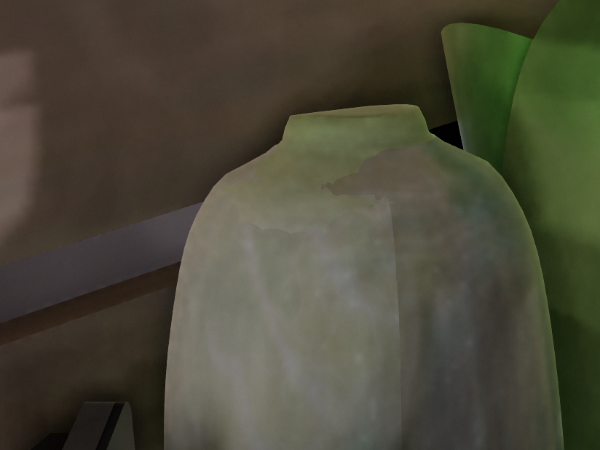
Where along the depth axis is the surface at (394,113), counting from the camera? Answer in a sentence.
Measured from the camera, the surface at (394,113) is 6.1 inches away.
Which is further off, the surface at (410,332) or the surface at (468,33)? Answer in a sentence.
For the surface at (410,332) versus the surface at (468,33), the deeper object is the surface at (468,33).
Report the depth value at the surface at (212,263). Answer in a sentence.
The camera is separated from the surface at (212,263) by 5.9 inches.
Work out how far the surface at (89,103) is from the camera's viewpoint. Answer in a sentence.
Seen from the camera, the surface at (89,103) lies at a depth of 6.8 inches.
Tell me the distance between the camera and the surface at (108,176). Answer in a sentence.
The scene depth at the surface at (108,176) is 7.0 inches.
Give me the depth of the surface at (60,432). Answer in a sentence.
In this image, the depth of the surface at (60,432) is roughly 7.3 inches.
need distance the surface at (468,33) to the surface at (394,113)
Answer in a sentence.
The distance separating the surface at (468,33) and the surface at (394,113) is roughly 1.3 inches.
